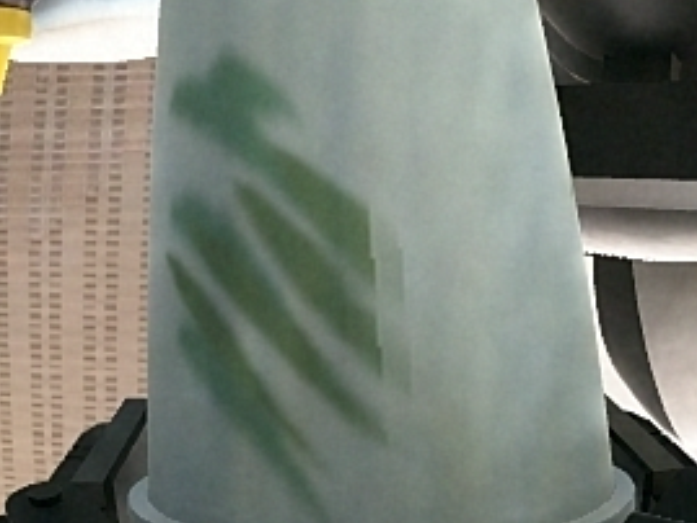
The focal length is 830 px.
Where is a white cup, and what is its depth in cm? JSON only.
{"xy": [459, 394], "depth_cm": 8.9}
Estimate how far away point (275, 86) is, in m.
0.092
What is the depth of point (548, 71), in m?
0.107
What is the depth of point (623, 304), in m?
0.267
